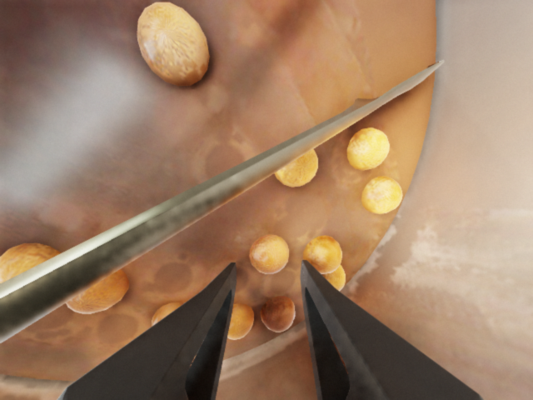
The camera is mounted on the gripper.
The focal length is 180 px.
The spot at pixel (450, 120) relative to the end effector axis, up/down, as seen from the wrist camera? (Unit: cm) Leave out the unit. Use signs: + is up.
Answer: 8.4
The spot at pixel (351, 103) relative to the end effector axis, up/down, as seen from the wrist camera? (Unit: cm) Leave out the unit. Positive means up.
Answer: 9.3
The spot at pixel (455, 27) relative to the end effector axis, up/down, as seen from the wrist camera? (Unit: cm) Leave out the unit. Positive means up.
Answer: 12.9
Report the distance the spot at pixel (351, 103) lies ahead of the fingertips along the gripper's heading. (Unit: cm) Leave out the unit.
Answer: 3.2
